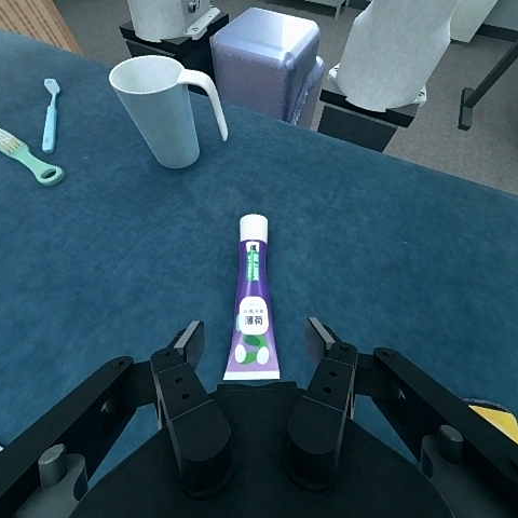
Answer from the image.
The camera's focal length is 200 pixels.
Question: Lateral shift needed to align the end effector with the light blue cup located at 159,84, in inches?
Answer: left by 4.8in

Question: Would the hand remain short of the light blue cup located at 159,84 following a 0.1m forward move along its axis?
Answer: yes

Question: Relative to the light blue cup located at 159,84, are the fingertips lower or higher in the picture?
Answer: lower

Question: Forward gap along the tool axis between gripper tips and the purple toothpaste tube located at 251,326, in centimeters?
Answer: around 4.4cm

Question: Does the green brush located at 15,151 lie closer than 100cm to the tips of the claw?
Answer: yes

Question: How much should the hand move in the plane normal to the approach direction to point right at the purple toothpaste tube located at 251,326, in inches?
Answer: left by 0.1in; down by 0.6in

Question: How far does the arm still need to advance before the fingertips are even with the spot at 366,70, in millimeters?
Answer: around 212mm

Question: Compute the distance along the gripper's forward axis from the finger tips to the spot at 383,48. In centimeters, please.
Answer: around 18.4cm

